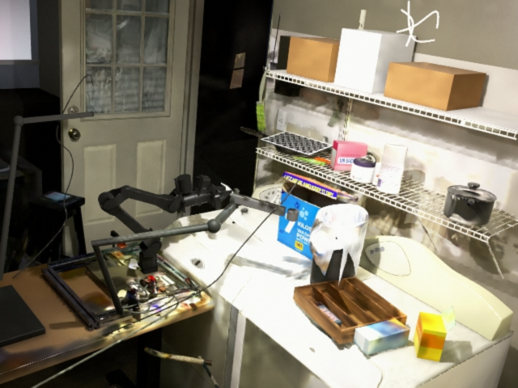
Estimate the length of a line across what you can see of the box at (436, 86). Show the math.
Real size ≈ 37.2 cm
Edge pixels: (387, 77), (480, 94)
Size in the image = sqrt((480 - 387)^2 + (94 - 77)^2) = 95 px
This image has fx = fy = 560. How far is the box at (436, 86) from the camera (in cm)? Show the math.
Depth = focal length * real size / size in the image = 560 * 37.2 / 95 = 219.3 cm
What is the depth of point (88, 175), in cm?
348.5
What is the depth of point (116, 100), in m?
3.46
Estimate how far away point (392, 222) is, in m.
2.66
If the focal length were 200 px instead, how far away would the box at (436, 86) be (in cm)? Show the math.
Depth = focal length * real size / size in the image = 200 * 37.2 / 95 = 78.3 cm
